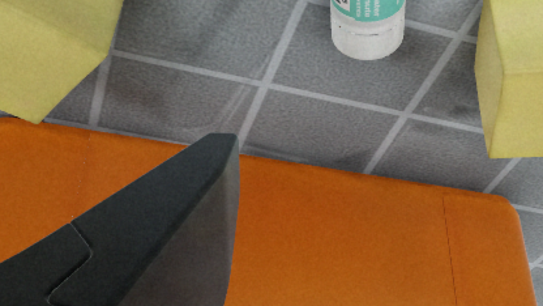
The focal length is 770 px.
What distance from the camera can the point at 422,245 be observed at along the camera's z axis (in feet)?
0.851

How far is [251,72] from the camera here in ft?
0.770

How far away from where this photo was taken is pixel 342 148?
265 mm

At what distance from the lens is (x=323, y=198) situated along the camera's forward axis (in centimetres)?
26.1

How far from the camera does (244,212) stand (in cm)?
25.1

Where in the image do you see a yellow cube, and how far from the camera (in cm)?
(530, 90), 18.6 cm

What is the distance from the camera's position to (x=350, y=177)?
0.883 ft

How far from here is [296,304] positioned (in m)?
0.236
